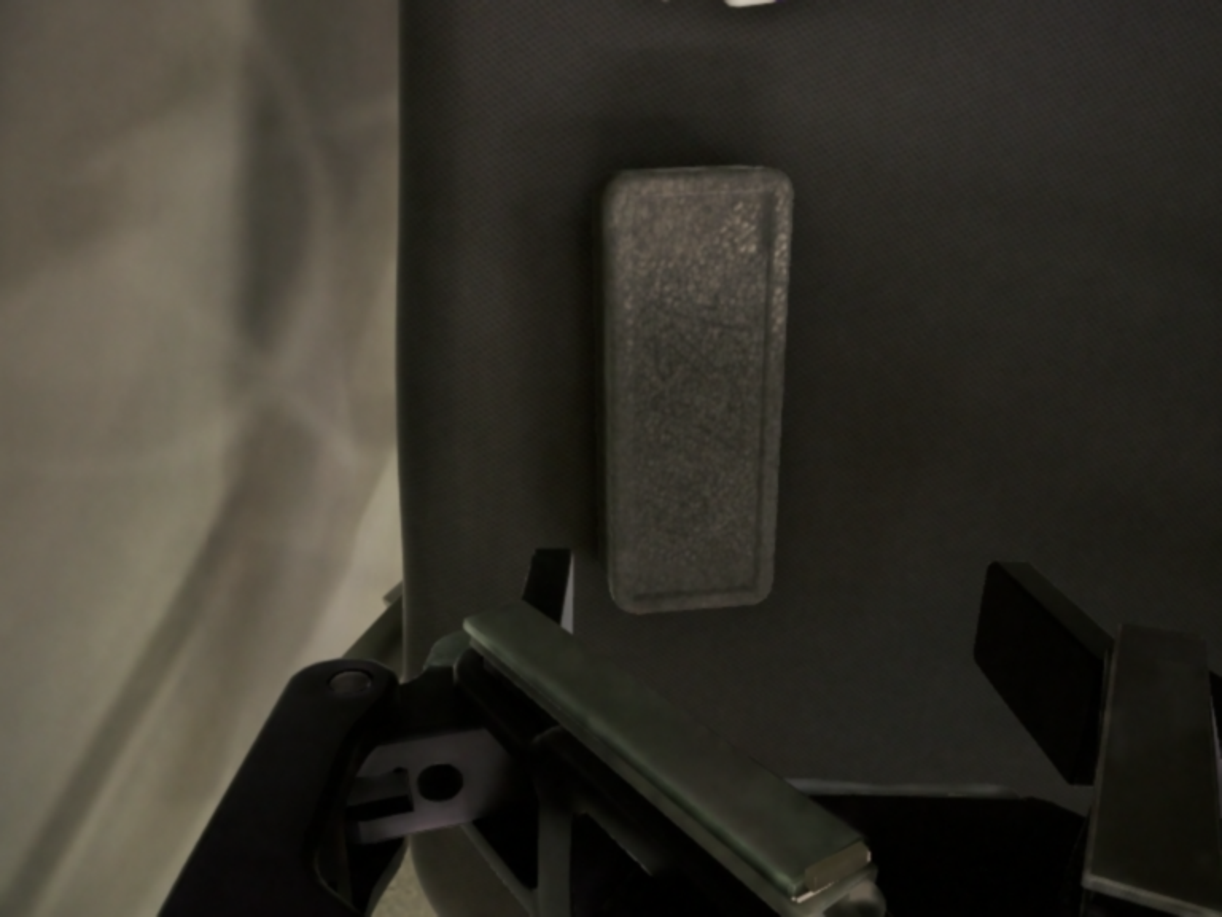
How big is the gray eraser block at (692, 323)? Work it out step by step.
True span: about 12.6 cm
Edge pixels: (692, 167), (692, 609)
Span in pixels = 609 - 167 = 442 px
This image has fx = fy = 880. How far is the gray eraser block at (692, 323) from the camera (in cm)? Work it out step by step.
Depth = focal length * true span / span in pixels = 880 * 12.6 / 442 = 25.1 cm
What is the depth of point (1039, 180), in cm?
26.0
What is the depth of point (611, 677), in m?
0.10
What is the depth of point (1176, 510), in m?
0.29
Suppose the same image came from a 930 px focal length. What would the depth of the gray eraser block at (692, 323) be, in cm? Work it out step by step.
Depth = focal length * true span / span in pixels = 930 * 12.6 / 442 = 26.5 cm
